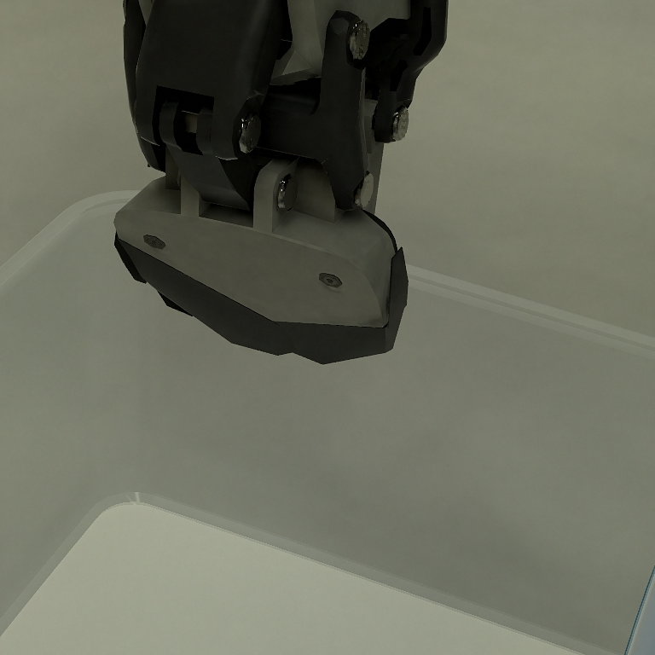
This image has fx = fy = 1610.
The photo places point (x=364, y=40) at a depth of 30.0 centimeters.
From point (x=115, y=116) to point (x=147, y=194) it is 24.1 centimeters.
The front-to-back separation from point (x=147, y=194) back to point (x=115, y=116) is 23.4 centimeters.
